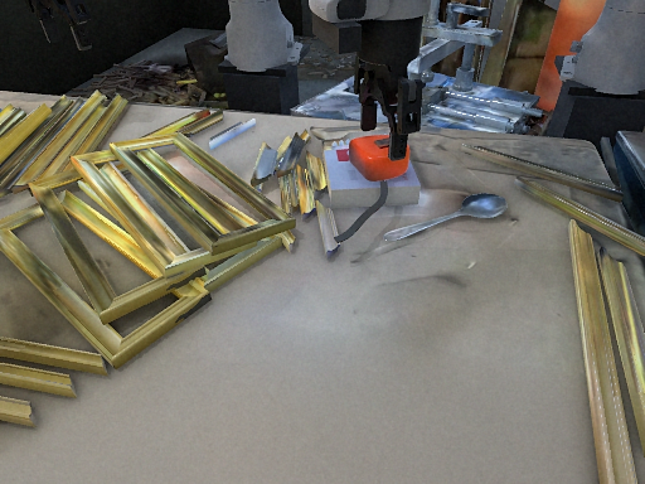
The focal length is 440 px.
Operator: depth from camera for the steel spoon at <479, 202>
Use a full sentence.
Robot: Relative to the camera, the steel spoon at <479, 202> sits at a depth of 0.595 m.
Operator: What's the camera's distance to the long gold molding strip at <620, 456>? Use a full sentence.
Robot: Looking through the camera, the long gold molding strip at <620, 456> is about 0.330 m away.
Operator: How far does the camera sit from pixel <83, 114>? Tell me briefly.
Robot: The camera is separated from pixel <83, 114> by 0.851 m.
Operator: Of the orange tape measure at <374, 146> and pixel <66, 250>, which is a longer way from the camera? Use a full sentence.
Robot: Of the orange tape measure at <374, 146> and pixel <66, 250>, the more distant from the viewpoint is the orange tape measure at <374, 146>.
Operator: Depth check: is pixel <500, 378> in front of pixel <384, 250> from the camera's point of view?
Robot: yes
Operator: Tell me the distance from the viewpoint to pixel <319, 330>. Tell me briefly.
Robot: Pixel <319, 330> lies at roughly 0.440 m from the camera.
